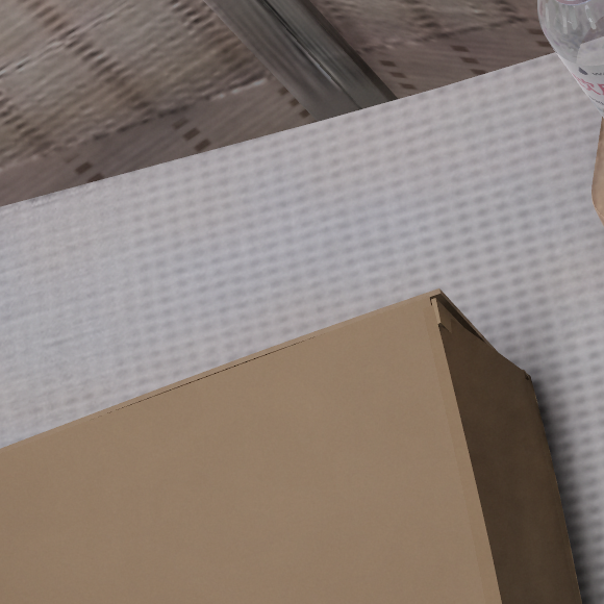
> Let me know the depth of pixel (187,413). I need it in m.
1.77 m.
> How far away from the viewer does pixel (578,116) sit in m?
1.89 m.
> Give me the depth of pixel (375,330). I need it in m.
1.75 m.
> So how far away from us is pixel (195,462) in this picture in m?
1.76 m.
> please estimate depth for pixel (73,487)
I need it in m.
1.79 m.
> Quick one: depth of pixel (82,73) in m?
2.19 m.
